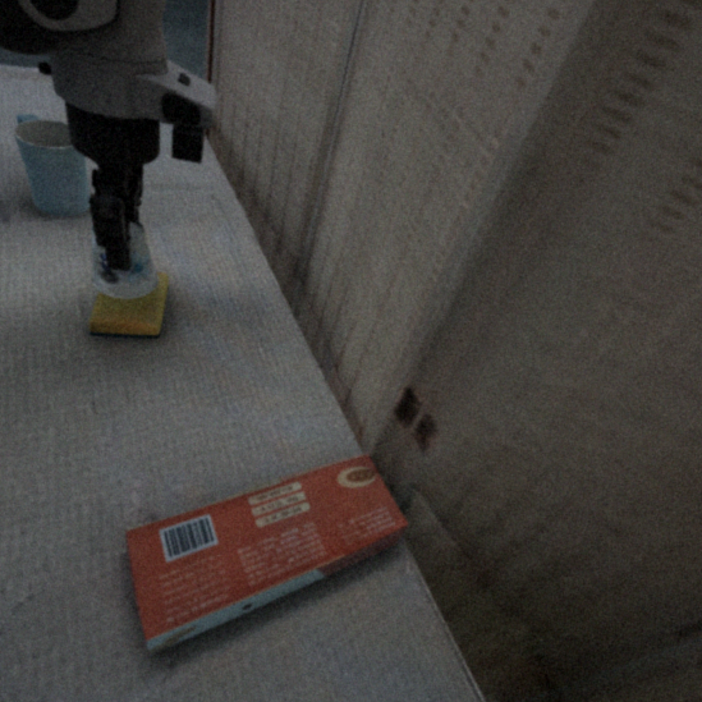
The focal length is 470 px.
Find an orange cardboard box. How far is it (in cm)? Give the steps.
Pixel: (317, 526)
Endpoints: (237, 492), (281, 595)
Apparent span = √((281 − 237)² + (595 − 492)²) = 112 px
True span ≈ 9.6 cm
Distance from the camera = focal length × true span ÷ apparent span = 470 × 9.6 ÷ 112 = 40.3 cm
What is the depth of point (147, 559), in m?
0.37
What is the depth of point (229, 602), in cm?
36.4
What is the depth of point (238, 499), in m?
0.42
